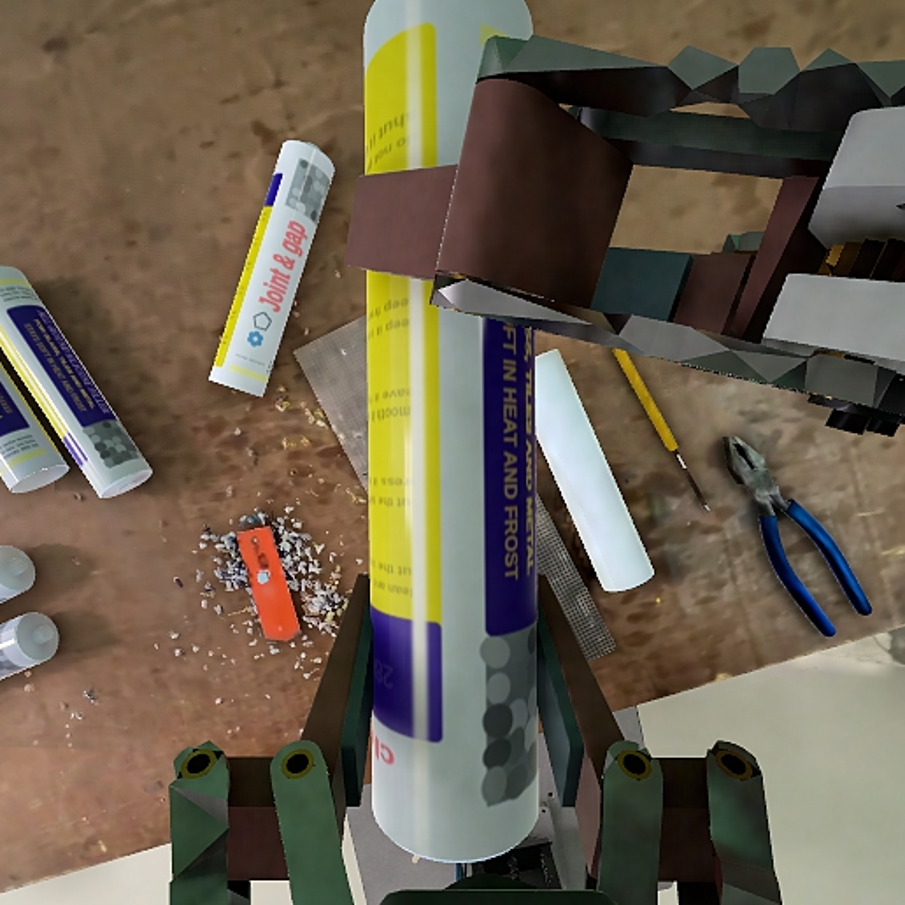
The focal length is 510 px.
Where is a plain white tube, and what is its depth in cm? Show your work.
Pixel: (612, 558)
Edge pixels: (557, 483), (606, 462)
Span in pixels = sqrt((606 - 557)^2 + (483 - 462)^2) = 53 px
True span: about 4.5 cm
Distance from the camera = focal length * true span / span in pixels = 510 * 4.5 / 53 = 43.3 cm
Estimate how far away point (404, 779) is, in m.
0.128
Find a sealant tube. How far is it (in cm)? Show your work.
Pixel: (286, 258)
Edge pixels: (235, 389), (313, 144)
Span in pixels = sqrt((313 - 235)^2 + (389 - 144)^2) = 257 px
True span: about 21.8 cm
Distance from the camera = focal length * true span / span in pixels = 510 * 21.8 / 257 = 43.3 cm
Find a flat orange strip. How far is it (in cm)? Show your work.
Pixel: (256, 556)
Edge pixels: (252, 529), (284, 641)
Span in pixels = sqrt((284 - 252)^2 + (641 - 529)^2) = 116 px
True span: about 11.1 cm
Distance from the camera = focal length * true span / span in pixels = 510 * 11.1 / 116 = 48.8 cm
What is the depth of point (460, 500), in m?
0.123
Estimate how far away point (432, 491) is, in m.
0.124
